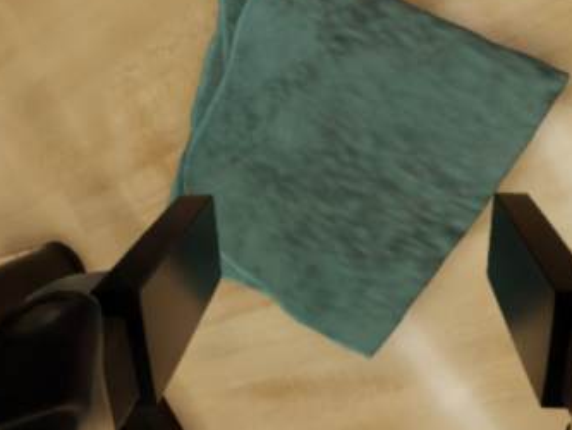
**Question:** Depth estimate for the teal towel at <365, 79>, please. I need it in millimeters. Tell me briefly.
**Answer:** The camera is separated from the teal towel at <365, 79> by 248 mm.

**Question:** Depth estimate for pixel <79, 231>, please. I need it in millimeters. Tell me briefly.
**Answer:** The camera is separated from pixel <79, 231> by 439 mm.

**Question:** Depth estimate for pixel <564, 131>, please. I need it in millimeters. Tell me briefly.
**Answer:** The camera is separated from pixel <564, 131> by 229 mm.

**Question:** Depth estimate for pixel <124, 229>, please. I need it in millimeters. Tell me briefly.
**Answer:** The camera is separated from pixel <124, 229> by 413 mm.

**Question:** Depth estimate for pixel <462, 420>, please. I need it in millimeters. Tell me briefly.
**Answer:** The camera is separated from pixel <462, 420> by 318 mm.

**Question:** Depth estimate for pixel <36, 305>, please. I need it in millimeters. Tell me briefly.
**Answer:** The camera is separated from pixel <36, 305> by 70 mm.

